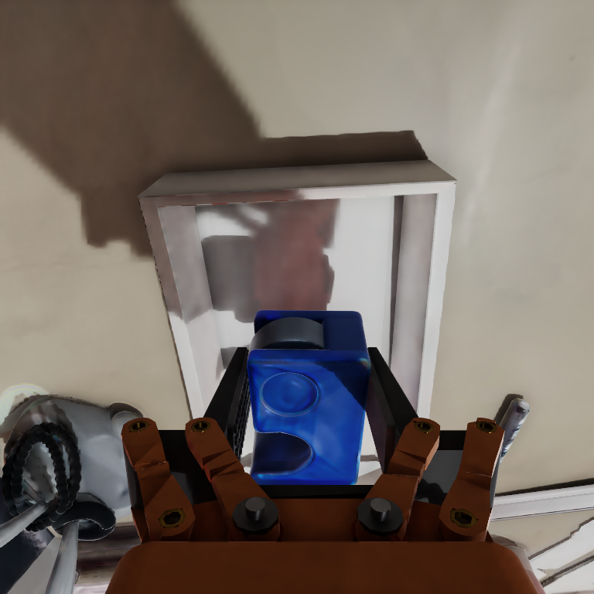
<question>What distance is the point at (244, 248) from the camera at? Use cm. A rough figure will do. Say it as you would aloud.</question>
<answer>twenty-three centimetres</answer>
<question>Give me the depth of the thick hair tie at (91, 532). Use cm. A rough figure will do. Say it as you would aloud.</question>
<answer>twenty-nine centimetres</answer>
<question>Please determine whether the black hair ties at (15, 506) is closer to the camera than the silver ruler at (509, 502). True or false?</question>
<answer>true</answer>
